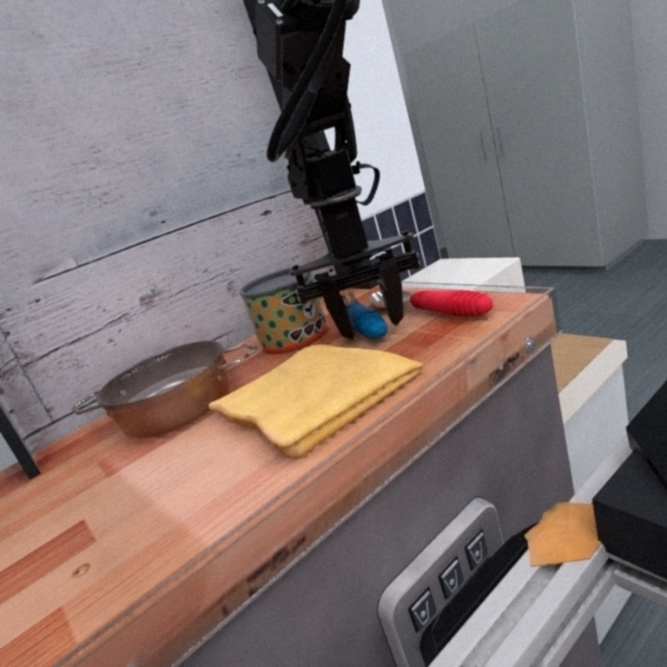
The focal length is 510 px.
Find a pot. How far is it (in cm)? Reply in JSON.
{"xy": [175, 376], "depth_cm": 45.2}
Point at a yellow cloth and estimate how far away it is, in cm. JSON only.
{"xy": [354, 380], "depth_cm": 33.4}
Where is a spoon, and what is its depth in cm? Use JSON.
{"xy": [476, 302], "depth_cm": 39.0}
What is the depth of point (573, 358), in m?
0.76
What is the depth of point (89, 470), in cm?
35.8
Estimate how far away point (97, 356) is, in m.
0.44
